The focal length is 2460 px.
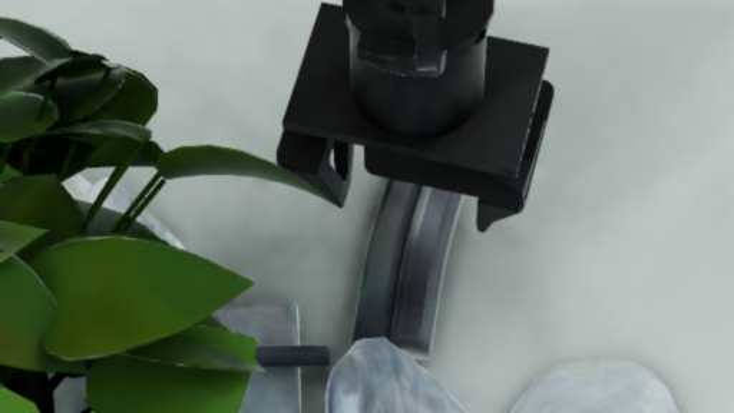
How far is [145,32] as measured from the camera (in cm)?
122.4

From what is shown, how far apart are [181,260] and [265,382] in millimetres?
205

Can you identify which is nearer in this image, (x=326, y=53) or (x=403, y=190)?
(x=326, y=53)

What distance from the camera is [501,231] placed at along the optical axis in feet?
3.859

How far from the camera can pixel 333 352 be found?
3.785ft

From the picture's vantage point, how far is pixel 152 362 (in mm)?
933

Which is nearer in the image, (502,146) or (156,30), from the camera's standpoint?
(502,146)

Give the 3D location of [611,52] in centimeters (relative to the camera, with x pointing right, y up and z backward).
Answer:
(12.0, 7.6, -121.3)

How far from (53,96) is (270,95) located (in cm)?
19.9

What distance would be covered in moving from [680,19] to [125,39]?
0.275 metres

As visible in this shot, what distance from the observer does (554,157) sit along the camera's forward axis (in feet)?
3.908

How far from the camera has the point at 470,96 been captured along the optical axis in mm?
1031

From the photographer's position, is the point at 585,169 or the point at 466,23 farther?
the point at 585,169

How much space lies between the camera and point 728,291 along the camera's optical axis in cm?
116.1

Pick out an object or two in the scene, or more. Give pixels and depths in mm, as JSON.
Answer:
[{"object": "thin dark bar", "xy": [284, 356], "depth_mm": 1121}]

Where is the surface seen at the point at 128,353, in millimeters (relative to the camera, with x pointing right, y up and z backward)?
(-88, -54, -909)

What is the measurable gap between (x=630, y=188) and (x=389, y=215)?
118 mm

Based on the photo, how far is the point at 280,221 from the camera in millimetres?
1181
